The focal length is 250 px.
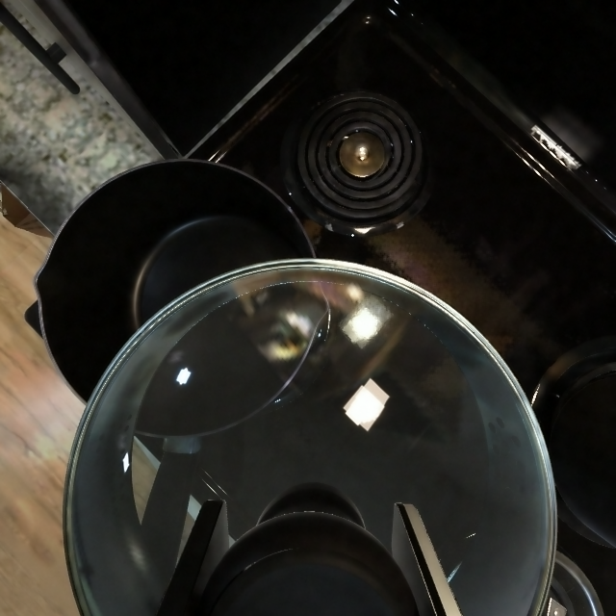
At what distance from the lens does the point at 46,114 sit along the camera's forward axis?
0.35m

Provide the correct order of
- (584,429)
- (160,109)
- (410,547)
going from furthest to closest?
(160,109), (584,429), (410,547)

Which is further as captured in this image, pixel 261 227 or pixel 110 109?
pixel 110 109

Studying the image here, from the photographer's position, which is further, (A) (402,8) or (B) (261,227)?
(A) (402,8)

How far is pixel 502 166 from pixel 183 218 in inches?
14.85

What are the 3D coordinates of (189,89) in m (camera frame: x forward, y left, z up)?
(0.285, 0.138, 0.255)

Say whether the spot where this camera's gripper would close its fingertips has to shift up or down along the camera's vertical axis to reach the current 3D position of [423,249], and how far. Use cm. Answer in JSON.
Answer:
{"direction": "up", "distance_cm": 13.8}

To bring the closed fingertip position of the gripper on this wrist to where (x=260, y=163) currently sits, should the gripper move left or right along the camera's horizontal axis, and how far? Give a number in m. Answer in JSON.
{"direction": "left", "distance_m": 0.057}

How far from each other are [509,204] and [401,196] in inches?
5.29

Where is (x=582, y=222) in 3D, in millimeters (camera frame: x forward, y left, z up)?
(292, -328, 102)

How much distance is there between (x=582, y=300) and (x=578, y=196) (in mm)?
122

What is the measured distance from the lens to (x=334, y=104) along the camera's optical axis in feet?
0.94

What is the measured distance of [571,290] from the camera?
28.8 cm

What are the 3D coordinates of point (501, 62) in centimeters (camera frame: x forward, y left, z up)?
(27.1, -21.5, 27.2)

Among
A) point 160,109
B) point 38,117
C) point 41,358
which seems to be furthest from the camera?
point 41,358

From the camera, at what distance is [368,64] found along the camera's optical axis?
30.2 centimetres

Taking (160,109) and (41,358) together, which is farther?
(41,358)

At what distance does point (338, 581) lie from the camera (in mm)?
52

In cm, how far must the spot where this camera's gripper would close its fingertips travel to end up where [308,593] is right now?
3.3

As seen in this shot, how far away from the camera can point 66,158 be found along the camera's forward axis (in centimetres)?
34.9

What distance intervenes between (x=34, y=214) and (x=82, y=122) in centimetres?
14.8

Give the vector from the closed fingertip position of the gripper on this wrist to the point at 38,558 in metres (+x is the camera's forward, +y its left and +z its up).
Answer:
(1.036, 1.227, -1.074)

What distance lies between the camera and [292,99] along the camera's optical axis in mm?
299

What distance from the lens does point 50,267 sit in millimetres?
182

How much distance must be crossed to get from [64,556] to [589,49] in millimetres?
2137

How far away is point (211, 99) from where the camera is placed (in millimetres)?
316

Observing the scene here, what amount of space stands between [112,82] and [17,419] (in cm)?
167.4
